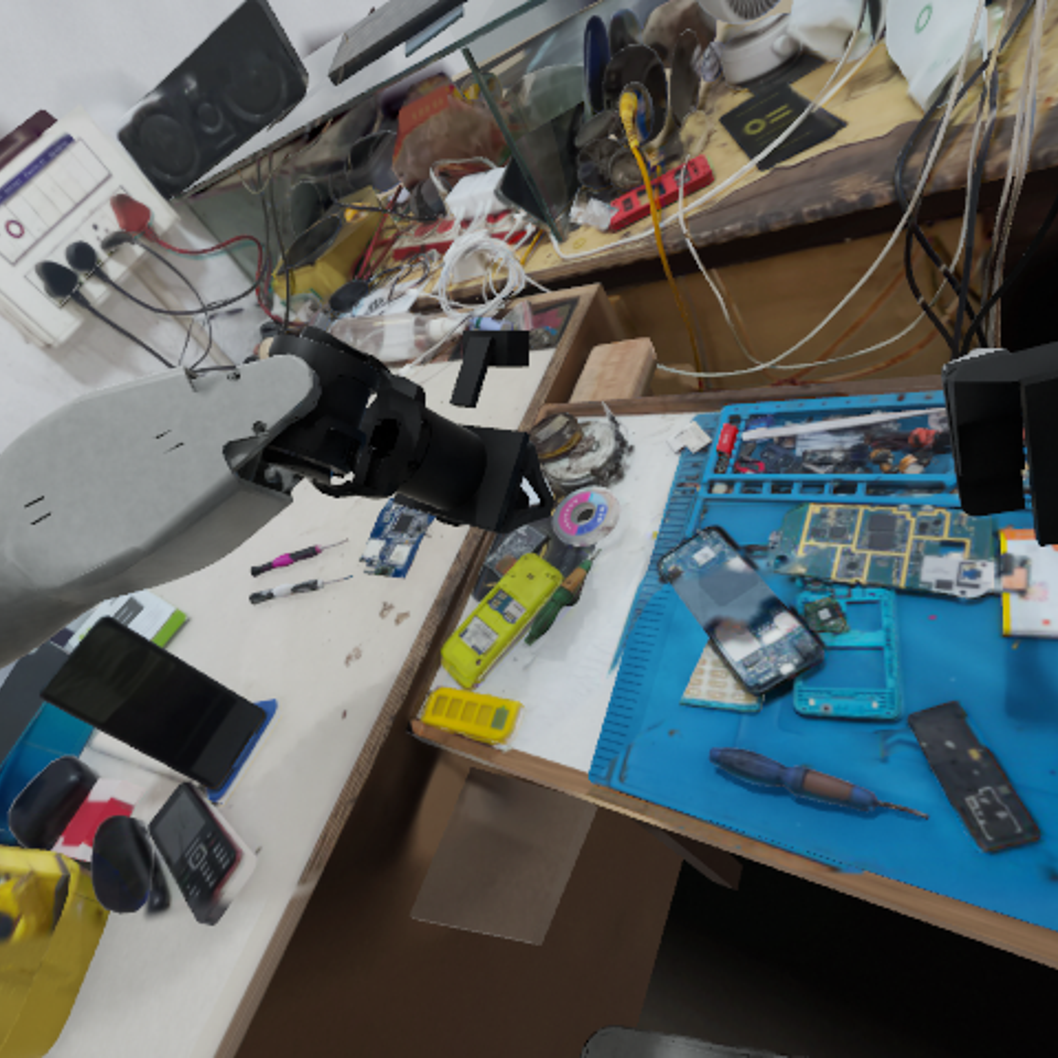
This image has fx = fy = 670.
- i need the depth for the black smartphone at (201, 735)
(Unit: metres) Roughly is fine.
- 0.58 m
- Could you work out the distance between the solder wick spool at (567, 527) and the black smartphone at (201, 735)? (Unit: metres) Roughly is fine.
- 0.36 m
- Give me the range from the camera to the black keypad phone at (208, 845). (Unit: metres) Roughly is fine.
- 0.56 m
